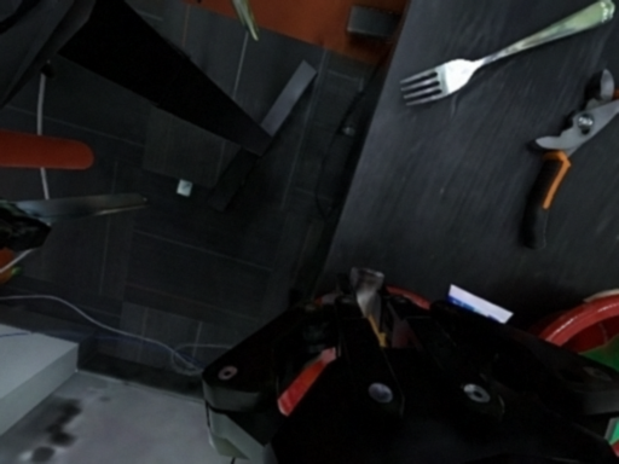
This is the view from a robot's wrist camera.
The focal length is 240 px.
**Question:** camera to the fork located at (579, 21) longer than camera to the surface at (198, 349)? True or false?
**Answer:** False.

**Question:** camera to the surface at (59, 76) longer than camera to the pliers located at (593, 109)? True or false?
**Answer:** True.

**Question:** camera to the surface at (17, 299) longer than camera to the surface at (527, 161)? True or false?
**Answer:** True.

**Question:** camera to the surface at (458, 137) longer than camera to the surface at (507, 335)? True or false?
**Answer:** True.

